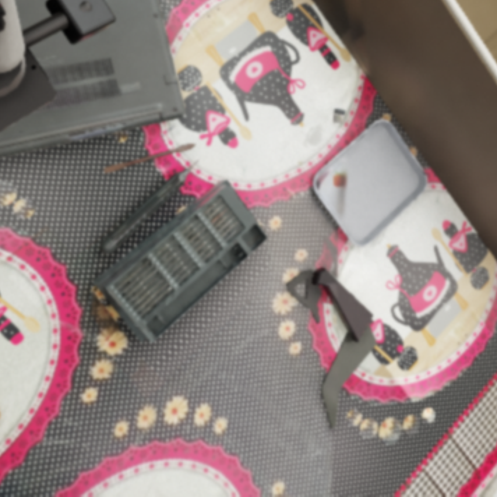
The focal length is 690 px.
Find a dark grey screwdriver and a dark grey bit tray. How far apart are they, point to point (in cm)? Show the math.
Dark grey screwdriver: pixel (175, 184), depth ≈ 81.5 cm
Dark grey bit tray: pixel (208, 235), depth ≈ 80.5 cm
Difference across the image ≈ 7.1 cm
Depth difference = 81.5 − 80.5 = 1.0 cm
Straight-line distance = √(difference across the image² + depth difference²) = √(7.1² + 1.0²) = 7.2 cm
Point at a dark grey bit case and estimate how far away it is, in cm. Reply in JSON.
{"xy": [127, 256], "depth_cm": 79.1}
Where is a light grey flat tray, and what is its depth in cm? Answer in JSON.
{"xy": [363, 194], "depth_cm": 93.0}
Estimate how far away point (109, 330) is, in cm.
79.8
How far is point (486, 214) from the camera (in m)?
0.987
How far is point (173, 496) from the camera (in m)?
0.820
